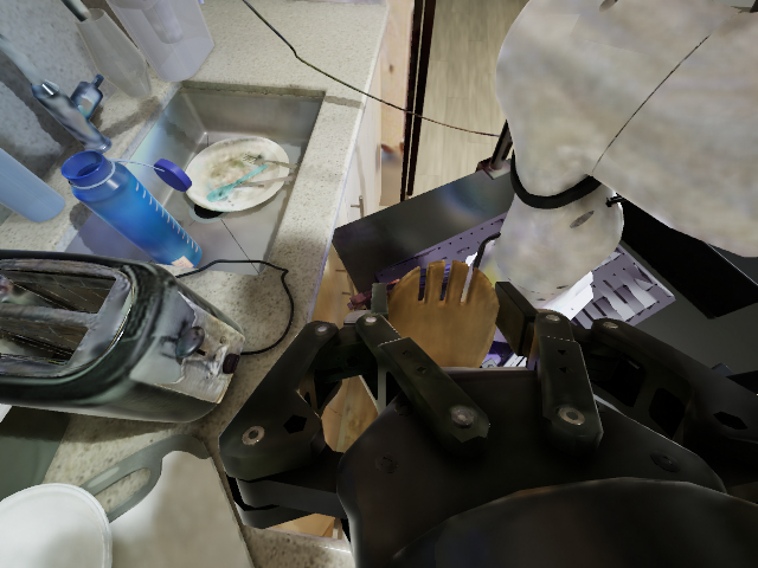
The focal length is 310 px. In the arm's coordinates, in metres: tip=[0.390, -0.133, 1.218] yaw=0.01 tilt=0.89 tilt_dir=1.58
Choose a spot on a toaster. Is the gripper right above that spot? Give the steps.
Toaster: pixel (140, 365)
Going straight down, the gripper lands at: (390, 423)
Gap right in the picture ≈ -0.245 m
Gap up in the picture ≈ -0.009 m (measured parallel to the ground, though from here the point appears above the landing spot)
Picture right, in the arm's axes = (cos(yaw), sin(yaw)) = (cos(0.01), sin(0.01)) = (1.000, 0.010)
Picture up, in the arm's axes = (-sin(yaw), cos(yaw)) = (-0.010, 1.000)
Move = gap right * picture right + gap up * picture up = -0.245 * (1.000, 0.010) + (-0.009) * (-0.010, 1.000) = (-0.245, -0.011) m
Target = tip + move = (0.390, -0.133) + (-0.245, -0.011) = (0.145, -0.144) m
Length of the move = sqrt((-0.245)^2 + (-0.011)^2) = 0.245 m
Lined up (within 0.02 m)? 0.245 >= 0.02, so no
